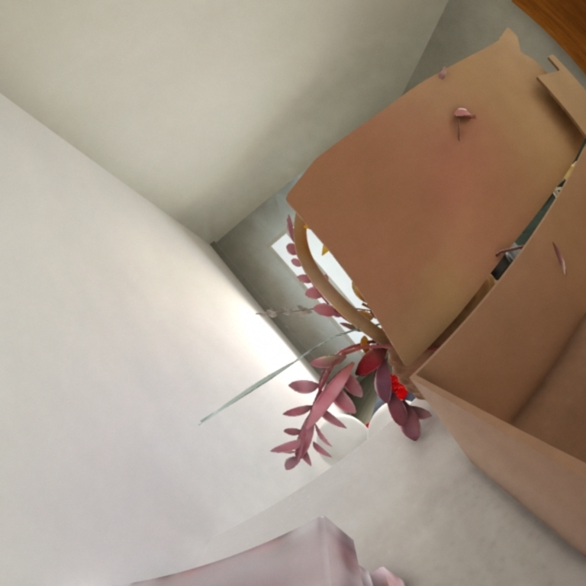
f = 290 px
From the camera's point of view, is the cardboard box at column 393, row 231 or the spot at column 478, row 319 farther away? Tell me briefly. The cardboard box at column 393, row 231 is the more distant one.
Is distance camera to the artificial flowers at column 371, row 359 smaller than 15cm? No
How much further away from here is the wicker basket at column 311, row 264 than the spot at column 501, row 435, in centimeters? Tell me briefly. The wicker basket at column 311, row 264 is farther by 18.3cm.
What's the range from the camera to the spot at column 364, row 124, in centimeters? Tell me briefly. Maybe 21.2cm.
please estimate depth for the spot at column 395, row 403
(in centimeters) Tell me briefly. Roughly 28.0cm.
